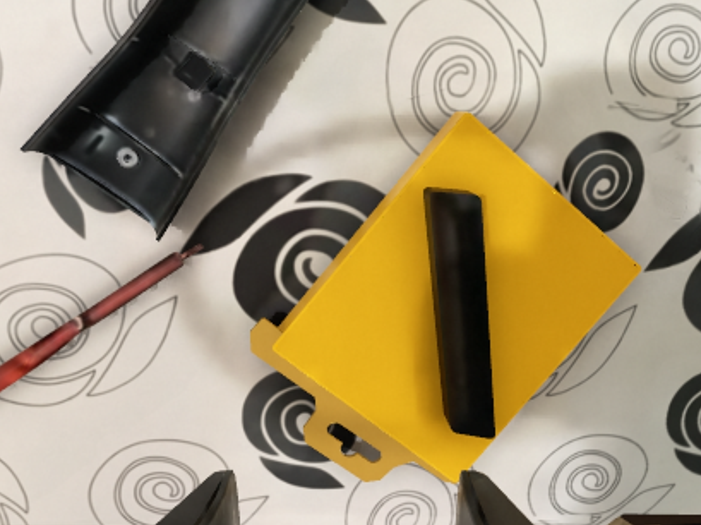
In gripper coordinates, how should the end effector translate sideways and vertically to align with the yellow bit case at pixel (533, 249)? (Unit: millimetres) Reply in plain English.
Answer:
The sideways and vertical offset from the gripper's axis to the yellow bit case at pixel (533, 249) is 73 mm right and 12 mm down.
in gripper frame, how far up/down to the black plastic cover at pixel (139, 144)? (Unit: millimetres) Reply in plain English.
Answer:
In the gripper's own frame, the vertical correction needed to align with the black plastic cover at pixel (139, 144) is 32 mm up.
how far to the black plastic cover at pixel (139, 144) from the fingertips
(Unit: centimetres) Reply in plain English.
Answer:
The separation between the fingertips and the black plastic cover at pixel (139, 144) measures 16.6 cm.
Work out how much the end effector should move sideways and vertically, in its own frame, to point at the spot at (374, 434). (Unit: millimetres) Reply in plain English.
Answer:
The in-plane displacement from the gripper axis to the spot at (374, 434) amounts to 9 mm right and 91 mm down.
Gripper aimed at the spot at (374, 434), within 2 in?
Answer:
nope
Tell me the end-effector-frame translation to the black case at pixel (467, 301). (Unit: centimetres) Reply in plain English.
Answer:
Measured from the fingertips in the end effector's frame, the black case at pixel (467, 301) lies 4.4 cm right, 2.7 cm down and 13.2 cm forward.
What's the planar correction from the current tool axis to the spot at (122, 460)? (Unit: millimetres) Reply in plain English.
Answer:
In the end effector's frame, pointing the fingers straight at the spot at (122, 460) calls for a shift of 101 mm left and 104 mm down.
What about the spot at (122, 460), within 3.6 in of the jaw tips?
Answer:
nope
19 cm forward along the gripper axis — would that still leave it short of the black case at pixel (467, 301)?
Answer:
nope
